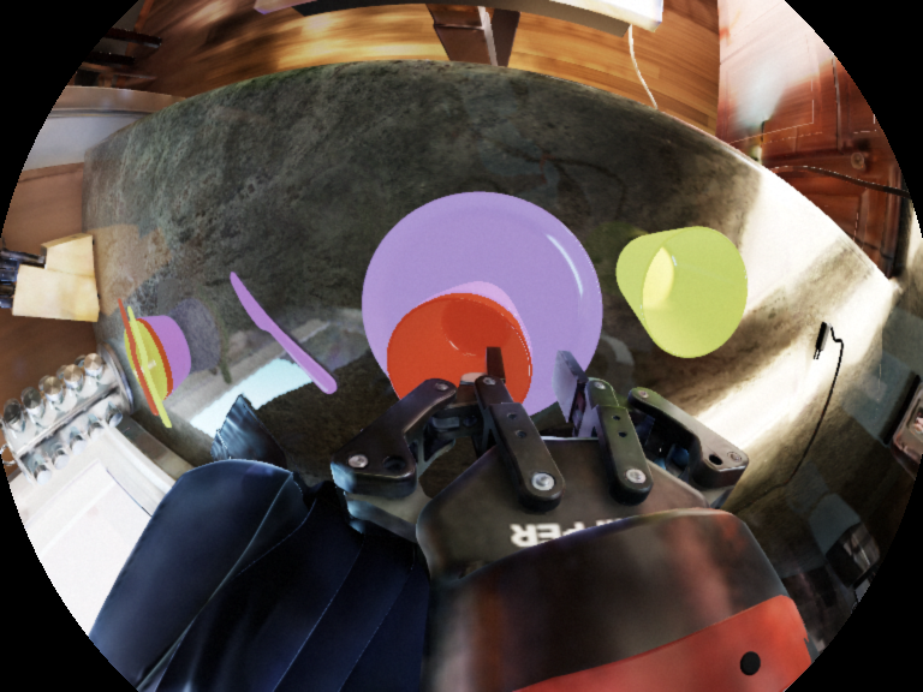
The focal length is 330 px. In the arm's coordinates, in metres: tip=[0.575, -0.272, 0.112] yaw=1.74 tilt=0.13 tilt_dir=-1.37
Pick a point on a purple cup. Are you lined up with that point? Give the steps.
Purple cup: pixel (487, 294)
Going straight down, the gripper lands at: (525, 355)
Gap right in the picture ~ -0.023 m
Gap up in the picture ~ 0.035 m
Picture right, in the arm's axes = (cos(yaw), sin(yaw)) = (cos(1.74), sin(1.74)) = (-0.168, 0.986)
Picture up, in the arm's axes = (-sin(yaw), cos(yaw)) = (-0.986, -0.168)
Move = gap right * picture right + gap up * picture up = -0.023 * (-0.168, 0.986) + 0.035 * (-0.986, -0.168) = (-0.031, -0.029) m
New position = tip + move = (0.575, -0.272) + (-0.031, -0.029) = (0.544, -0.301) m
Distance to move = sqrt((-0.031)**2 + (-0.029)**2) = 0.042 m
Lined up (within 0.02 m)? 0.042 >= 0.02, so no
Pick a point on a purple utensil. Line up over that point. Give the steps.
Purple utensil: pixel (290, 346)
Going straight down, the gripper lands at: (525, 355)
Gap right in the picture ~ -0.222 m
Gap up in the picture ~ -0.050 m (measured parallel to the ground, though from here the point appears above the landing spot)
Picture right, in the arm's axes = (cos(yaw), sin(yaw)) = (cos(1.74), sin(1.74)) = (-0.168, 0.986)
Picture up, in the arm's axes = (-sin(yaw), cos(yaw)) = (-0.986, -0.168)
Move = gap right * picture right + gap up * picture up = -0.222 * (-0.168, 0.986) + (-0.050) * (-0.986, -0.168) = (0.087, -0.210) m
New position = tip + move = (0.575, -0.272) + (0.087, -0.210) = (0.662, -0.482) m
Distance to move = sqrt(0.087**2 + (-0.210)**2) = 0.227 m
Lined up to begin with (within 0.02 m)? 0.227 >= 0.02, so no
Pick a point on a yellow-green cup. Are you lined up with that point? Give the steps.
Yellow-green cup: pixel (695, 316)
Going straight down, the gripper lands at: (525, 355)
Gap right in the picture ~ 0.121 m
Gap up in the picture ~ 0.030 m
Picture right, in the arm's axes = (cos(yaw), sin(yaw)) = (cos(1.74), sin(1.74)) = (-0.168, 0.986)
Picture up, in the arm's axes = (-sin(yaw), cos(yaw)) = (-0.986, -0.168)
Move = gap right * picture right + gap up * picture up = 0.121 * (-0.168, 0.986) + 0.030 * (-0.986, -0.168) = (-0.050, 0.114) m
New position = tip + move = (0.575, -0.272) + (-0.050, 0.114) = (0.525, -0.158) m
Distance to move = sqrt((-0.050)**2 + 0.114**2) = 0.124 m
Lined up (within 0.02 m)? 0.124 >= 0.02, so no
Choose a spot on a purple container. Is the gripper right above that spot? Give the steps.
Purple container: pixel (174, 338)
Going straight down, the gripper lands at: (525, 355)
Gap right in the picture ~ -0.425 m
Gap up in the picture ~ -0.056 m (measured parallel to the ground, though from here the point appears above the landing spot)
Picture right, in the arm's axes = (cos(yaw), sin(yaw)) = (cos(1.74), sin(1.74)) = (-0.168, 0.986)
Picture up, in the arm's axes = (-sin(yaw), cos(yaw)) = (-0.986, -0.168)
Move = gap right * picture right + gap up * picture up = -0.425 * (-0.168, 0.986) + (-0.056) * (-0.986, -0.168) = (0.127, -0.410) m
New position = tip + move = (0.575, -0.272) + (0.127, -0.410) = (0.702, -0.682) m
Distance to move = sqrt(0.127**2 + (-0.410)**2) = 0.429 m
Lined up (within 0.02 m)? 0.429 >= 0.02, so no
